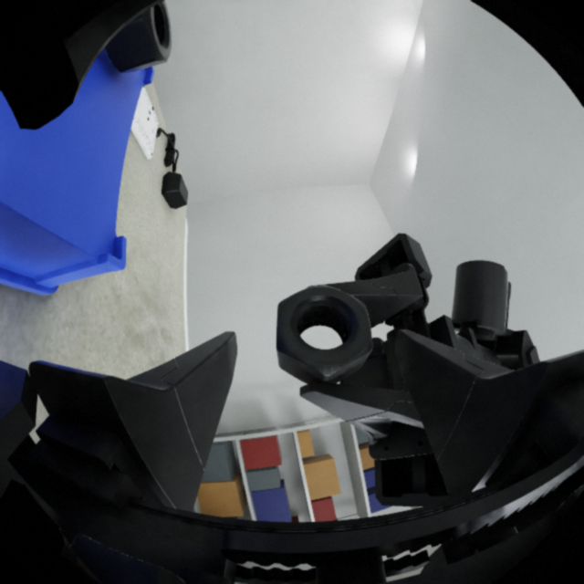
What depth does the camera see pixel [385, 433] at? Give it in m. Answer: 0.131 m
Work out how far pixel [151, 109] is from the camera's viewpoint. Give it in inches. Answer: 11.3 in
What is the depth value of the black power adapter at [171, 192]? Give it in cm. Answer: 36.3 cm
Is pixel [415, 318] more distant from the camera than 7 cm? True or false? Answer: true
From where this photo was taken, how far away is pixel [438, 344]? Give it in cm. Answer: 8.5 cm
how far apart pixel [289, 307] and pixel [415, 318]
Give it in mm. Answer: 100 mm
